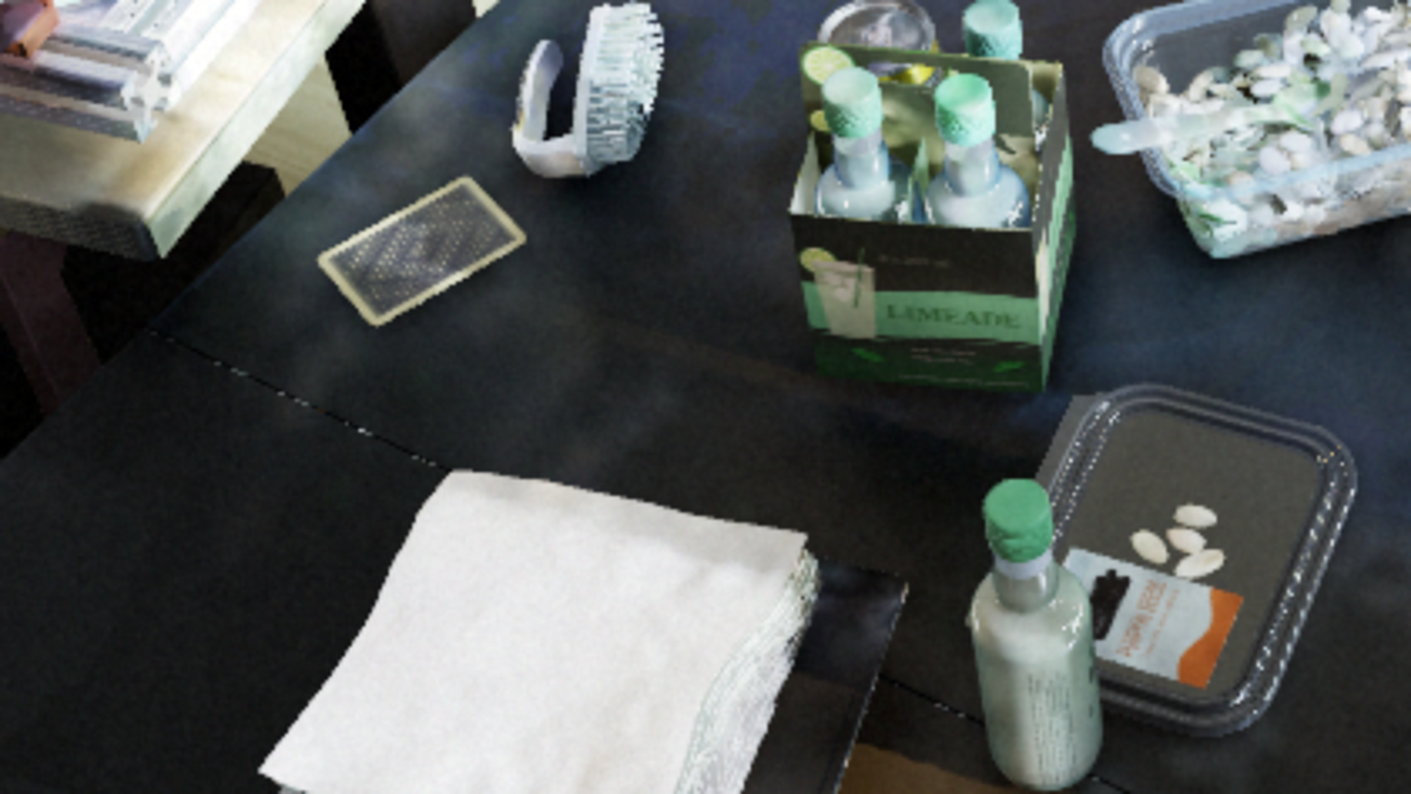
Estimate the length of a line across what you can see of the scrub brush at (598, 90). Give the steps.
True size ≈ 7.3 cm
Endpoints: (523, 75), (652, 101)
Size in the image = √((652 − 523)² + (101 − 75)²) = 132 px
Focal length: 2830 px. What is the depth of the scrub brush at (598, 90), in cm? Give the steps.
Depth = focal length × true size ÷ size in the image = 2830 × 7.3 ÷ 132 = 156.5 cm
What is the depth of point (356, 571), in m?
1.280
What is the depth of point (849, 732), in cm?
115.4
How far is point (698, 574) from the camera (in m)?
1.162
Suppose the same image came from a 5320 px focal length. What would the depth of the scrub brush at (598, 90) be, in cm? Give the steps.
Depth = focal length × true size ÷ size in the image = 5320 × 7.3 ÷ 132 = 294.2 cm
